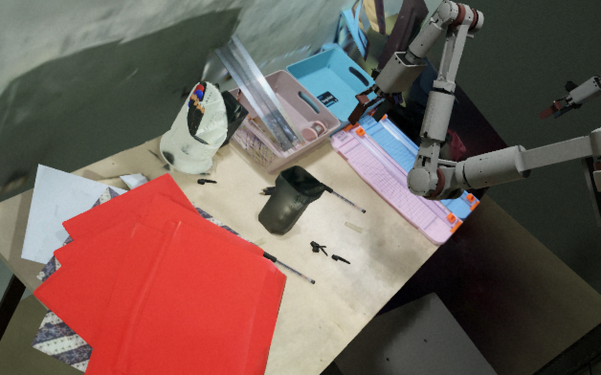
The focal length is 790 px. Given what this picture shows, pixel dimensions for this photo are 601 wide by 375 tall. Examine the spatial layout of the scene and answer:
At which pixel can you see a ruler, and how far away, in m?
[286,126], 1.998 m

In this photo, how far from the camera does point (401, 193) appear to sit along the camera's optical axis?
2.091 m

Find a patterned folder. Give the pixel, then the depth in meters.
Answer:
(60, 343), 1.264 meters

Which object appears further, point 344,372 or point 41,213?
point 344,372

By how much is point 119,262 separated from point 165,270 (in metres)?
0.083

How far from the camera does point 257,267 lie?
151.3cm

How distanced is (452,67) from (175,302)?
2.392 feet

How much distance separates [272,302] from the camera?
1504mm

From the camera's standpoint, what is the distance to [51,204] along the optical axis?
1424 millimetres

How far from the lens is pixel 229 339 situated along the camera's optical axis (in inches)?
55.14

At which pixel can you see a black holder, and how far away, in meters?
(298, 190), 1.741 meters

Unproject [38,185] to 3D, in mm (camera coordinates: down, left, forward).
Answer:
(-4, 477, 1437)

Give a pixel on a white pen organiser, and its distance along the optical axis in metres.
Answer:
(176,141), 1.702 metres

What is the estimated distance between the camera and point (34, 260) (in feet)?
4.344

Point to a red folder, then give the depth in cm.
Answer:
[119, 312], 133.2 cm

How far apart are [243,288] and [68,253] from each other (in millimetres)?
325

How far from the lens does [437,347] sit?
238.5 cm

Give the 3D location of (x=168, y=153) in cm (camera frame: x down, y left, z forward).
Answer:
(-7.4, 28.8, 172.4)

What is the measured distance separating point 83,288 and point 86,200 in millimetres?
218

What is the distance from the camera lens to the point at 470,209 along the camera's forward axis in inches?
87.14

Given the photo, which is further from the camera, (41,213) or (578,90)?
(578,90)

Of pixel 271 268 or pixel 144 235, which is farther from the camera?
pixel 271 268
